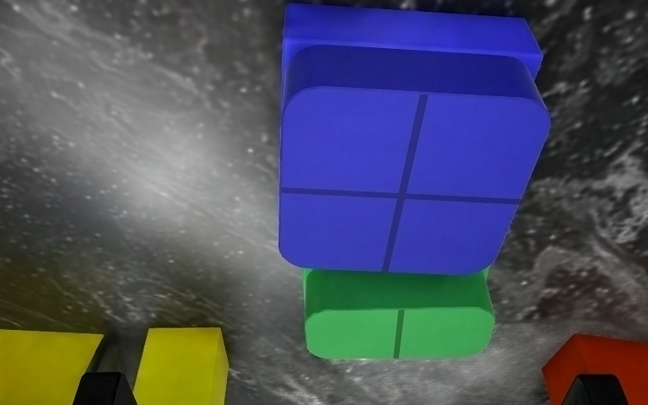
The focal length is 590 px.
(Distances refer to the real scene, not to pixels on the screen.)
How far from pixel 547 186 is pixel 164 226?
0.132m

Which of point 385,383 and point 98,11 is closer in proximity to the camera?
point 98,11

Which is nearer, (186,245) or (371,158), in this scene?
(371,158)

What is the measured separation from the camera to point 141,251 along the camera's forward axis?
21.8cm

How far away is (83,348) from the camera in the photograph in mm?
250

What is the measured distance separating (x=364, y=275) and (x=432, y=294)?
0.073ft

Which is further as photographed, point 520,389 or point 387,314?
point 520,389

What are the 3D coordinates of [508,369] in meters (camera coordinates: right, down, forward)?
(0.086, 0.078, 0.277)

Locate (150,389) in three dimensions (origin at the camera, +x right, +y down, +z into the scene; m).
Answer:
(-0.068, 0.073, 0.232)

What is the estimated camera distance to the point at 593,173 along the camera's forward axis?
0.192 m

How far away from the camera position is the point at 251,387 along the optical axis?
0.288 m

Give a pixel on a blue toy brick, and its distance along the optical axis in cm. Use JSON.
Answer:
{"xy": [366, 191], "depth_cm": 14.7}

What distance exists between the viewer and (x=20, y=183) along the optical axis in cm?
19.5

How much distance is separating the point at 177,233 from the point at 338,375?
0.116 metres

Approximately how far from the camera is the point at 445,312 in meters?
0.183

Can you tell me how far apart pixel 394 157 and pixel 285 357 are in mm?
157

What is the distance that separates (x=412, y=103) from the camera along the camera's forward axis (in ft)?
0.423

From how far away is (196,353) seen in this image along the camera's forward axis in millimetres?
243
